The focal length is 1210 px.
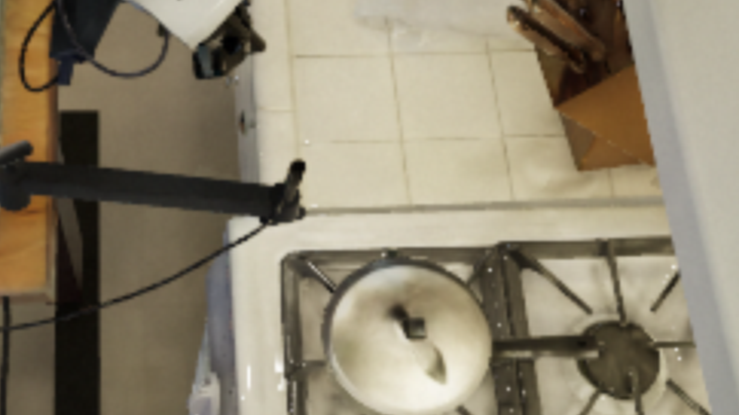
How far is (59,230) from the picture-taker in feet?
5.63

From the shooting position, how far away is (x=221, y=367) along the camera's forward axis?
122.9cm

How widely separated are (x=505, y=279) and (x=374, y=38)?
32.0cm

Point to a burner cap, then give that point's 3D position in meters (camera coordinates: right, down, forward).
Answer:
[627,349], at (0.264, 0.145, 1.226)

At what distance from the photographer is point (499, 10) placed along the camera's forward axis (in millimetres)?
1387

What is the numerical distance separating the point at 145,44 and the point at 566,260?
4.545ft

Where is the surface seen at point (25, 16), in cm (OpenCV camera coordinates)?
(-41.4, -22.9, 147.1)

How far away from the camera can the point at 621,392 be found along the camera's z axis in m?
1.20

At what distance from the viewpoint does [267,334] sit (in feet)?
3.90

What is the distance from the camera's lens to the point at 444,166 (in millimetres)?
1296

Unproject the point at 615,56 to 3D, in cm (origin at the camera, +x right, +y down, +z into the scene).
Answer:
(22.9, -14.0, 113.5)

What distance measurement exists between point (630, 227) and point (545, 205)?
0.09 meters

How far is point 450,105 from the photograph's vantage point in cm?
133.3

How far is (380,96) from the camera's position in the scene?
1.33 meters

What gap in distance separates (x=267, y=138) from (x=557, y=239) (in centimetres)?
32.6
